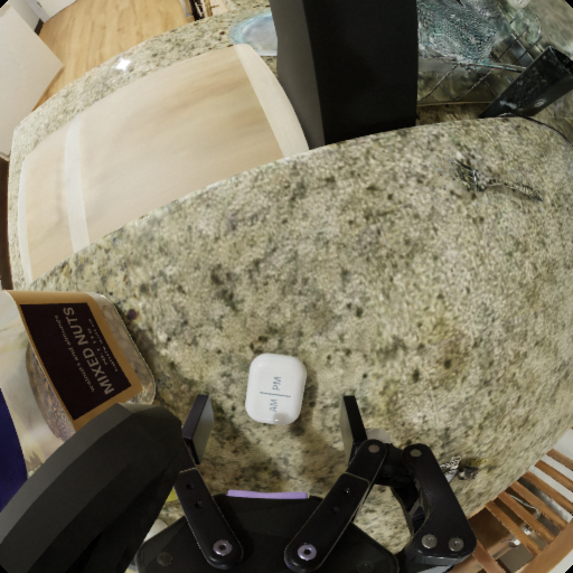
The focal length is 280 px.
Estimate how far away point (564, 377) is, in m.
0.23
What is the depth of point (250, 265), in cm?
22.5
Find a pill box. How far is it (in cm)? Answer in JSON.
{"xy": [276, 381], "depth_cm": 20.1}
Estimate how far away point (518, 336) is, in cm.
22.9
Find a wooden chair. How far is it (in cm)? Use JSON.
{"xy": [500, 496], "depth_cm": 43.6}
